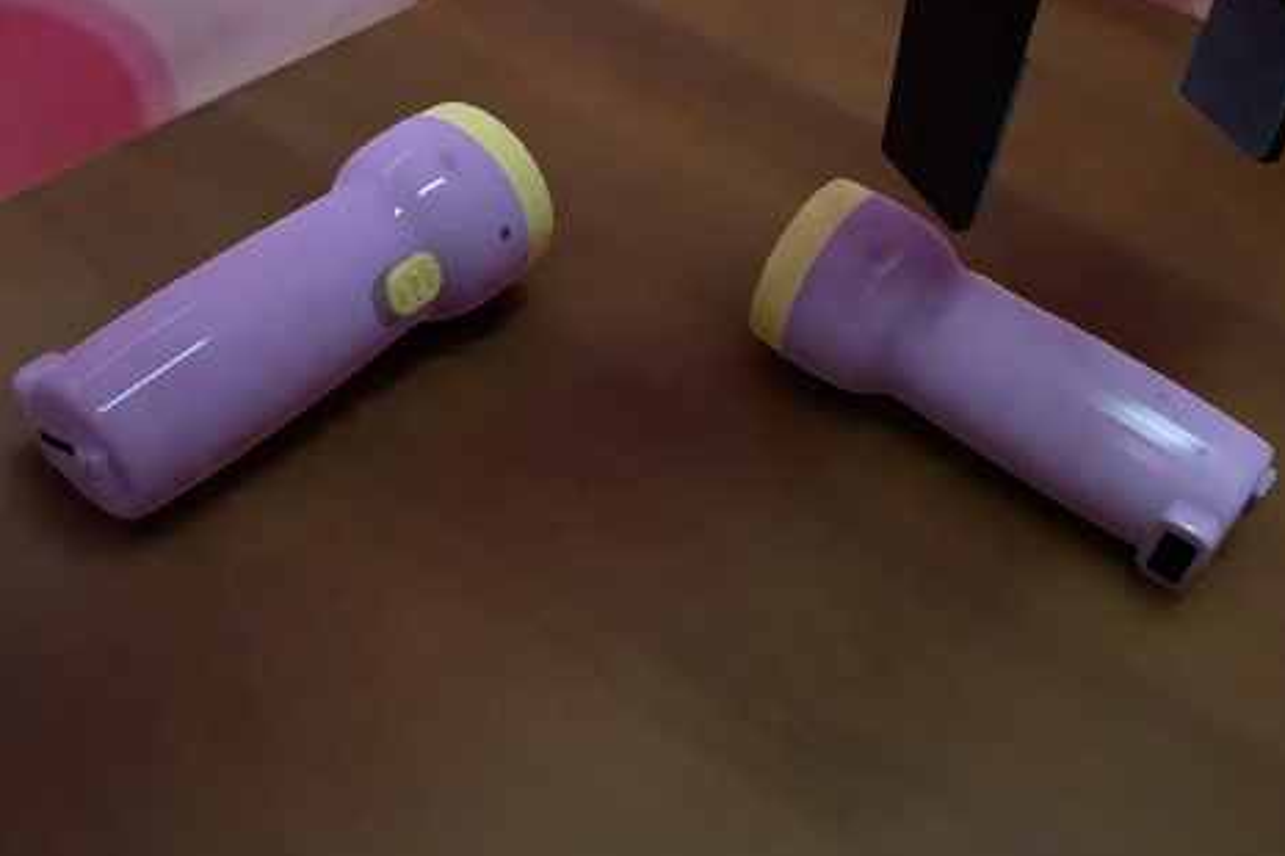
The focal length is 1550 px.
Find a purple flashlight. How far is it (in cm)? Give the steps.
Pixel: (957, 349)
Edge pixels: (779, 243), (1235, 517)
Apparent size = sqrt((1235 - 779)**2 + (517 - 243)**2) = 532 px
Actual size ~ 11.6 cm
Depth = focal length * actual size / apparent size = 1550 * 11.6 / 532 = 33.8 cm
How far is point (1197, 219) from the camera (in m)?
0.46
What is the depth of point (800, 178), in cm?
44.1
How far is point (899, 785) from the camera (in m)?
0.30
